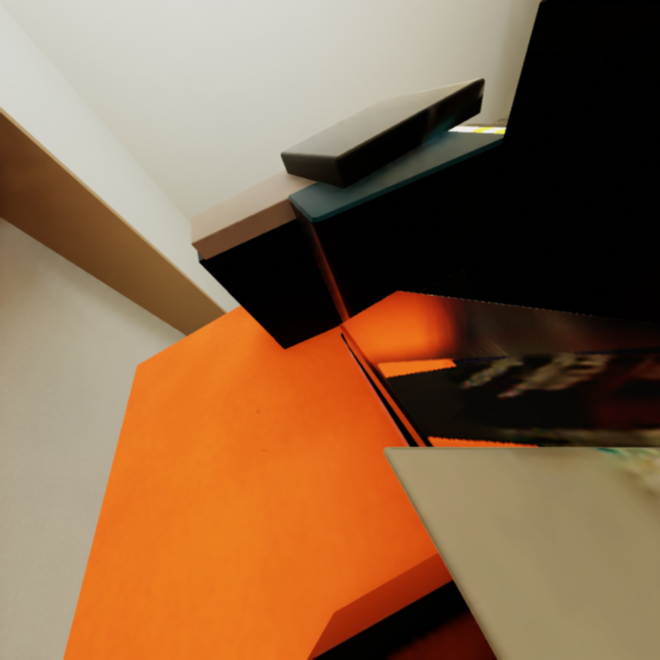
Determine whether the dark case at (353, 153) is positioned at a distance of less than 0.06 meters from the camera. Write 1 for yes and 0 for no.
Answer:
0
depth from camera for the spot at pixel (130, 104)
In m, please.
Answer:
1.113 meters
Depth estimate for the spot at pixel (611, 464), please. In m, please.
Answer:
0.044 meters
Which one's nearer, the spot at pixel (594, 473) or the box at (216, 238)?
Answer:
the spot at pixel (594, 473)
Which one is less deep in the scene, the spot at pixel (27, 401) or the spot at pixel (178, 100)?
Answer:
the spot at pixel (27, 401)
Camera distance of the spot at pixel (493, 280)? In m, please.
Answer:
0.103 meters
